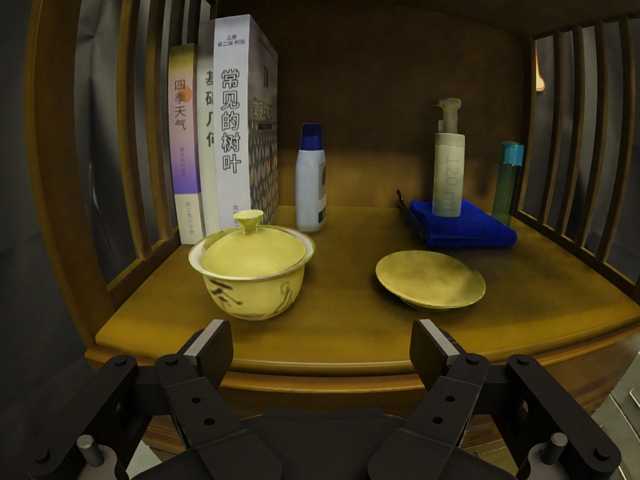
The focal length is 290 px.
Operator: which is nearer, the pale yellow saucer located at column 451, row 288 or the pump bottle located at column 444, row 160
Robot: the pale yellow saucer
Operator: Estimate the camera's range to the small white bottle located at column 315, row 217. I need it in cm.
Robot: 35.8 centimeters
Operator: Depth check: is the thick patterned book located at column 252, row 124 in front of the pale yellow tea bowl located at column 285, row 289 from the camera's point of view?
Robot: no
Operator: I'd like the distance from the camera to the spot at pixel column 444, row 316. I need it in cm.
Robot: 20.6 centimeters
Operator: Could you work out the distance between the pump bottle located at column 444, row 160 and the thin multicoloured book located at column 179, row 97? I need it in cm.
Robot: 35.7 centimeters
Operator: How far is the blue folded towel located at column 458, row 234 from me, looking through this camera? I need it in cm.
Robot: 31.9 centimeters
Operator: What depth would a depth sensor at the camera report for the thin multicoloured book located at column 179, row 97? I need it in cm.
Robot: 26.0 centimeters
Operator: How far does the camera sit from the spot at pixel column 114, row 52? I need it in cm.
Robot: 60.4 centimeters
